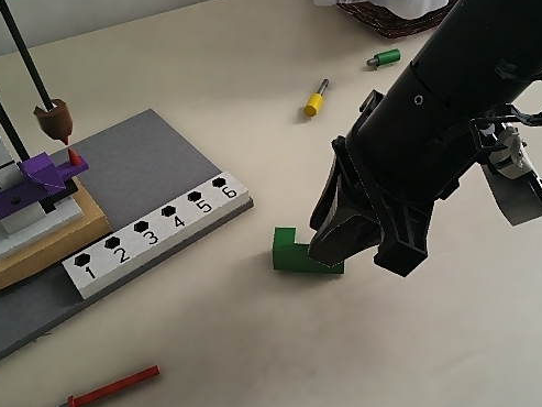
Measured from the camera, the pin near x=318, y=100 is 53.0 cm away.
Of the spot at pixel x=33, y=50 and the red rod near x=126, y=382, the one nearer the lens is the red rod near x=126, y=382.
The 3D distance between the collar near x=35, y=169 and the bob near x=62, y=122 comes to 4.0 cm.
